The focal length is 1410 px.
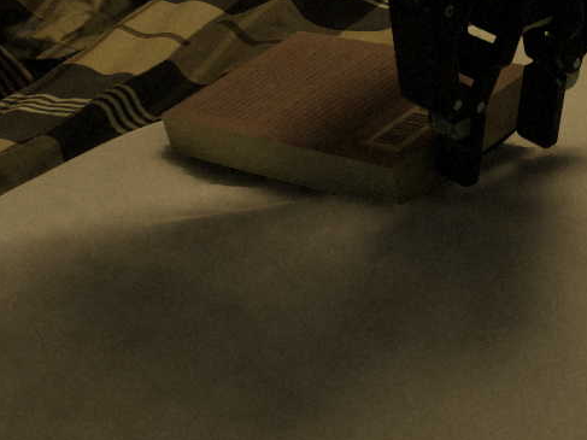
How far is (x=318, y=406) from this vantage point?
0.529m

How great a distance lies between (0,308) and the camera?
599 millimetres

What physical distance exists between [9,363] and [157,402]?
6.9 cm

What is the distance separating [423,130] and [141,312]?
166 millimetres

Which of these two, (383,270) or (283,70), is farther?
(283,70)

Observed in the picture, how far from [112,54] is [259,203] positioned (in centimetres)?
64.3

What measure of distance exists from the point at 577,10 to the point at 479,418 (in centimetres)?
20.4

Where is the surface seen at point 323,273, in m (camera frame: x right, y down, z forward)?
(0.013, 0.022, 0.596)

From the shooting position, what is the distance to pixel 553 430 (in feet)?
1.766

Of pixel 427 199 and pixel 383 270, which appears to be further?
pixel 427 199

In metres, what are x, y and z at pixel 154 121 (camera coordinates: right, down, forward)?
(-0.109, -0.078, 1.122)

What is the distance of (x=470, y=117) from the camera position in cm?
61.9

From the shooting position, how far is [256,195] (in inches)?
27.49

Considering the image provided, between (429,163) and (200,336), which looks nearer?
(200,336)

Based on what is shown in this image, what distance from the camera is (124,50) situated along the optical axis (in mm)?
1301

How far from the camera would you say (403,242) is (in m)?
0.613

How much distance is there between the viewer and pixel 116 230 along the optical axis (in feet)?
2.135
